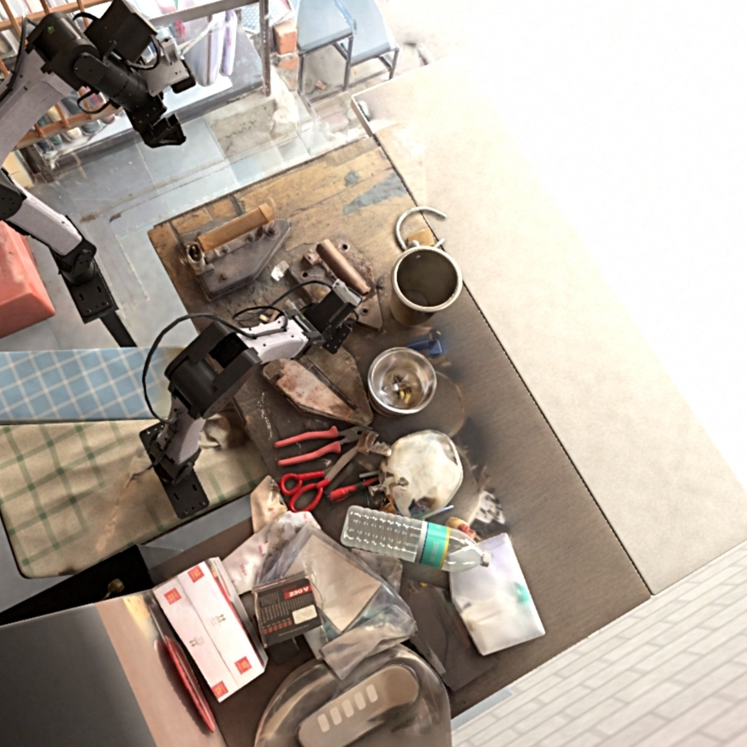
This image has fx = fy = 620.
check: width of the round metal container @ (x=400, y=377) < 0.19 metres?

yes

check: width of the white plastic bag @ (x=438, y=471) < 0.21 metres?

yes

check: width of the clear plastic water bottle @ (x=455, y=546) < 0.04 metres?

no

Along its longest axis, how long is the clear plastic water bottle @ (x=455, y=546)? Roughly is fine.

around 0.27 metres

